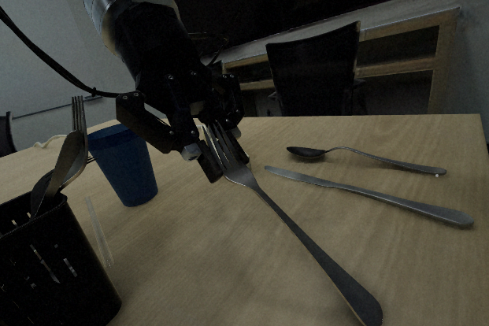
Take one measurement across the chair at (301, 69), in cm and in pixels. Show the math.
True size ≈ 43.8 cm
Endpoints: (271, 71), (355, 68)
Apparent size = sqrt((355 - 271)^2 + (71 - 68)^2) = 84 px
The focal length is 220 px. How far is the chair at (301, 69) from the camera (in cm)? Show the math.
Distance = focal length * true size / apparent size = 220 * 43.8 / 84 = 114.7 cm
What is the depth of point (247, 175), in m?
0.198
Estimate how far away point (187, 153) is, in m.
0.194
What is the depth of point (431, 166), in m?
0.277
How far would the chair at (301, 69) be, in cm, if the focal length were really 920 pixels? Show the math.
Distance = focal length * true size / apparent size = 920 * 43.8 / 84 = 479.7 cm
